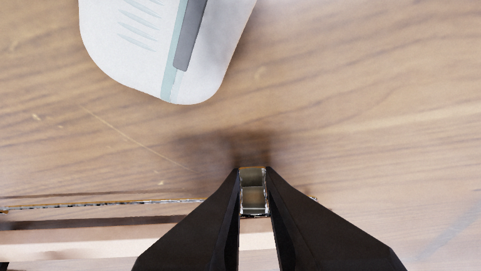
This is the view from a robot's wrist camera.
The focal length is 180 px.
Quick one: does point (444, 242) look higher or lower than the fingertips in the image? Lower.
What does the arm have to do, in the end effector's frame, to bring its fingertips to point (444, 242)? Right: 21.8 cm, down: 11.9 cm and forward: 3.0 cm.
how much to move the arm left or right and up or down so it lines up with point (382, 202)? Right: 10.7 cm and down: 3.8 cm.
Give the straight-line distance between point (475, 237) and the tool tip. 26.6 cm.
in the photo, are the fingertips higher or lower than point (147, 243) Higher.
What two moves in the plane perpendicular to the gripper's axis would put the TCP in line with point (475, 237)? Right: 24.2 cm and down: 10.7 cm.
